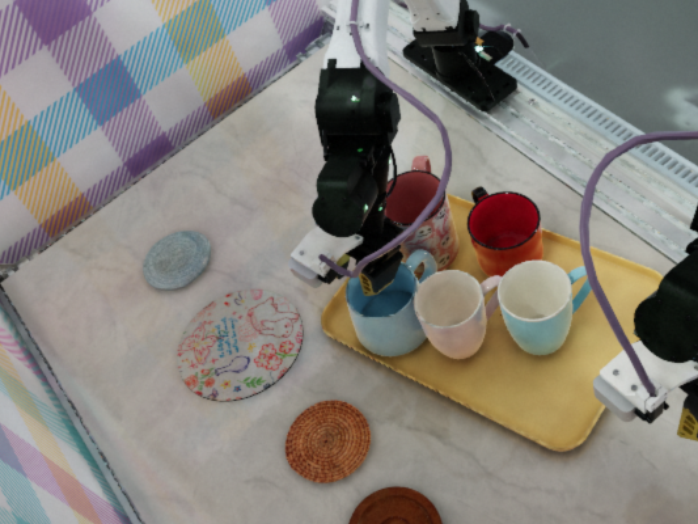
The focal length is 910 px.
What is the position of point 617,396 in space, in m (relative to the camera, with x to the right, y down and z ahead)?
(0.229, 0.115, 0.787)

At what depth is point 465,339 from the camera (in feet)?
3.547

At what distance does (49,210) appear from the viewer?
1.500m

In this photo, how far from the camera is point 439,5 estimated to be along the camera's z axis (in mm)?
1220

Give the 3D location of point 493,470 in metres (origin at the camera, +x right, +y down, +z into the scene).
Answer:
(0.166, 0.242, 1.057)

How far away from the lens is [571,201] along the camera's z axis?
48.99 inches

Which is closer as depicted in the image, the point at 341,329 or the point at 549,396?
the point at 549,396

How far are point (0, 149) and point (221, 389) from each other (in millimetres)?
533

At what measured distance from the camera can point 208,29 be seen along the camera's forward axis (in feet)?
4.881

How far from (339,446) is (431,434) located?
113 millimetres

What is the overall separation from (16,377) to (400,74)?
74.9 centimetres

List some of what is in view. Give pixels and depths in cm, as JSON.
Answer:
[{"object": "red cup", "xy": [504, 241], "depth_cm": 121.6}, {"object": "pale pink cup", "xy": [440, 300], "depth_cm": 113.7}, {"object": "brown woven coaster", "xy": [335, 438], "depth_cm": 112.2}, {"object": "colourful patterned round coaster", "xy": [263, 328], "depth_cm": 124.7}, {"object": "small blue-grey round coaster", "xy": [172, 250], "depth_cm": 136.5}]

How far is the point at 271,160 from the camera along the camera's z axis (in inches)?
56.25

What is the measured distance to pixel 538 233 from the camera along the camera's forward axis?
1133 millimetres

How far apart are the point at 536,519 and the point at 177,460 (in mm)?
456

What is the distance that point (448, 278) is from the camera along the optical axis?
1107 millimetres

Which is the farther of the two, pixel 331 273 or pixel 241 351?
pixel 241 351
